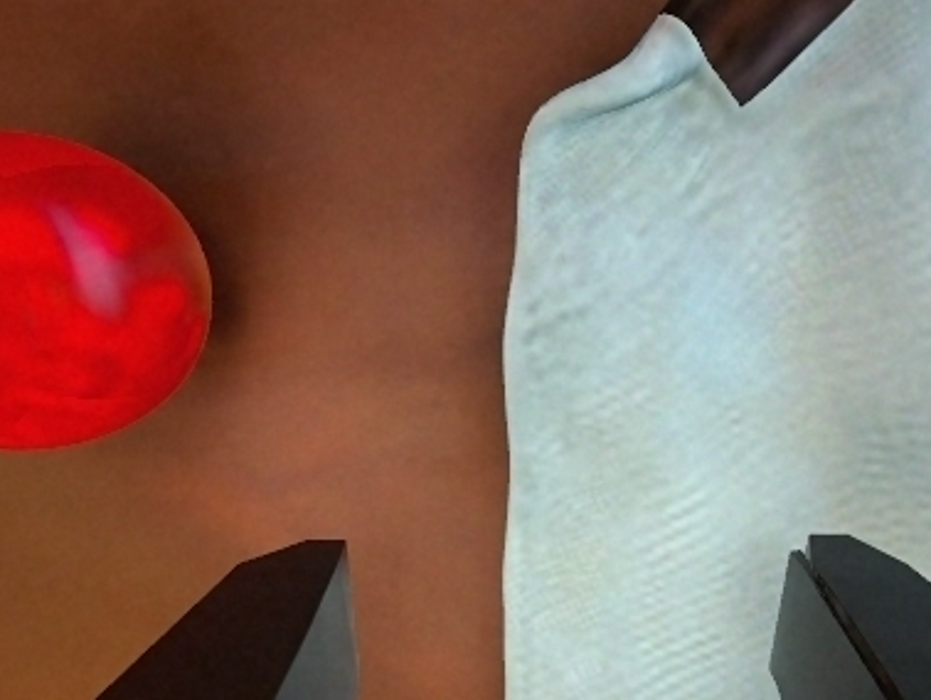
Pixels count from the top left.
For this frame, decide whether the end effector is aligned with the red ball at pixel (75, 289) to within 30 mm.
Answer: no
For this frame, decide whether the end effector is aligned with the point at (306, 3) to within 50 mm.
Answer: no
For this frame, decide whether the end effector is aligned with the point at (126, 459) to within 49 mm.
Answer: no
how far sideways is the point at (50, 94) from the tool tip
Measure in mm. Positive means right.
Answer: -90
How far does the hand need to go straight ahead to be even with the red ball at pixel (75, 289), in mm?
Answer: 11
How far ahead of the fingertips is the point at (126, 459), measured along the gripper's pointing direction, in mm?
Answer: 41
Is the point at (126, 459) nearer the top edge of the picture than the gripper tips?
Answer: yes
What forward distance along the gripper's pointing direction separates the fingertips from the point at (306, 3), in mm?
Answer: 52
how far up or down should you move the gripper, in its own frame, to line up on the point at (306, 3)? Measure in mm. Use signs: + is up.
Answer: +70
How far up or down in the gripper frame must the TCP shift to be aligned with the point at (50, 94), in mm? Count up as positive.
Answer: +57
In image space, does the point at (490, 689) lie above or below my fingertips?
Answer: below
